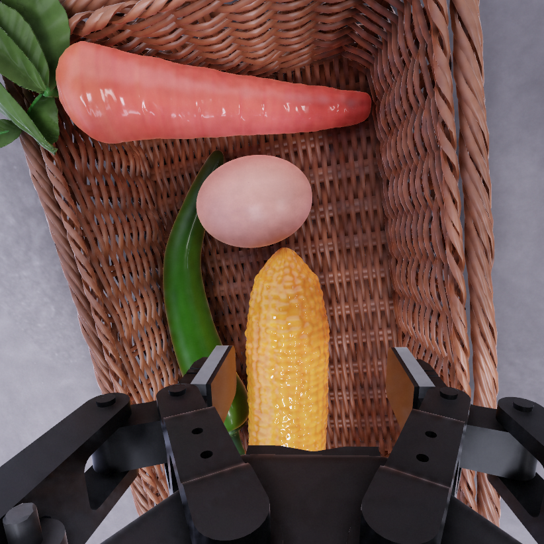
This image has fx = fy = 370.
- please estimate depth for the pinkish brown egg seen at (243,185)
a: 8.2 cm
b: 16.9 cm
- b
- Judging from the image, how far is the orange red carrot seen at (127,96) from the pinkish brown egg seen at (243,185)?
a: 5.8 cm
b: 3.3 cm
- a
- What depth would a depth sensor at the camera report for the orange red carrot seen at (127,96)?
a: 16.6 cm
b: 11.3 cm
- a
- How do the point at (13,358) and the point at (33,12) compare, which is closer to the camera?
a: the point at (13,358)
b: the point at (33,12)
- b
- Of the point at (81,382) and the point at (488,507), which is a longer way from the camera?
a: the point at (81,382)
b: the point at (488,507)
- a
- Depth to the point at (524,224), please.
a: 18.7 cm
b: 36.0 cm
c: 69.5 cm
- a
- The point at (532,352) — depth?
a: 28.0 cm
b: 19.4 cm
c: 40.5 cm
d: 13.4 cm
- b
- What's the z-distance of the point at (227,300) from the camera?
a: 64.7 cm
b: 13.4 cm
c: 22.7 cm
d: 38.3 cm
- c
